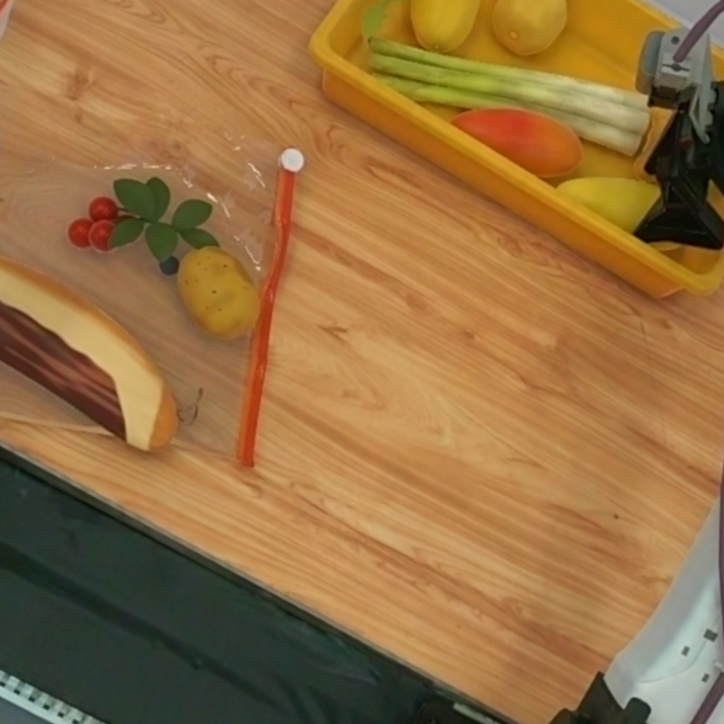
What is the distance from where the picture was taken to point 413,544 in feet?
2.620

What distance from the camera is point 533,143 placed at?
3.040 feet

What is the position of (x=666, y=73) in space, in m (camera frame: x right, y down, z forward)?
(0.205, -0.194, 0.754)

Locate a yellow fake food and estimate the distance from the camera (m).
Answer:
(232, 304), 0.785 m

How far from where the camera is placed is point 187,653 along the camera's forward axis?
2.363 ft

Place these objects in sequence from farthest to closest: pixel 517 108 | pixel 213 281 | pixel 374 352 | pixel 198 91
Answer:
pixel 517 108 → pixel 198 91 → pixel 374 352 → pixel 213 281

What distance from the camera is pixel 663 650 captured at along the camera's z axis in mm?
615

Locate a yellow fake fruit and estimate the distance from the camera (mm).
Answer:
[518,11], 982 mm

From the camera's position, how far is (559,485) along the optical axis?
852 millimetres

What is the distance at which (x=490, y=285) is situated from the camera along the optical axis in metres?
0.913

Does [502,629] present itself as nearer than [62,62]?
Yes

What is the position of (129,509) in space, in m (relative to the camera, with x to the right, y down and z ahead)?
(-0.158, 0.100, 0.752)

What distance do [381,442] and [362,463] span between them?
0.91 inches

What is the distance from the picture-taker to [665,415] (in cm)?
90.7

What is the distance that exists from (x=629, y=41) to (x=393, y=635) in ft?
1.958

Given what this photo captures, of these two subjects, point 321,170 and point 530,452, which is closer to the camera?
point 530,452

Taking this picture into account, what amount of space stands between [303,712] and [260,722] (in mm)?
30

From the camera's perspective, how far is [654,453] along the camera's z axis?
0.889 meters

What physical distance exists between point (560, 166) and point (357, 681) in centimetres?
46.0
